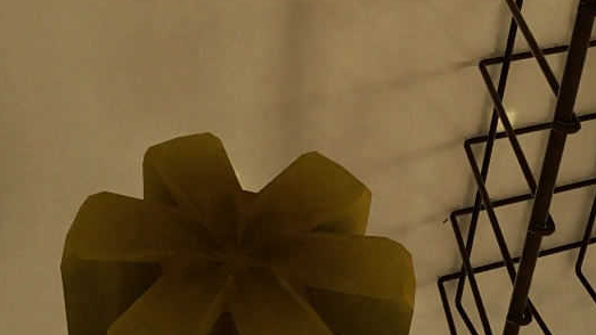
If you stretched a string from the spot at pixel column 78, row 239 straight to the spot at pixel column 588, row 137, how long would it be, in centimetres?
27.1

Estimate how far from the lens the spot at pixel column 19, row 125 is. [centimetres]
28.3

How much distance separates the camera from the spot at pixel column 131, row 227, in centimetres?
15.7

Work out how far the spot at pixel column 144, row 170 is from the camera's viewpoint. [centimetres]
17.2

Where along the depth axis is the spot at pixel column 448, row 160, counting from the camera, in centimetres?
36.2

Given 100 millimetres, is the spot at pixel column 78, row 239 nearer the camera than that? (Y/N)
N.

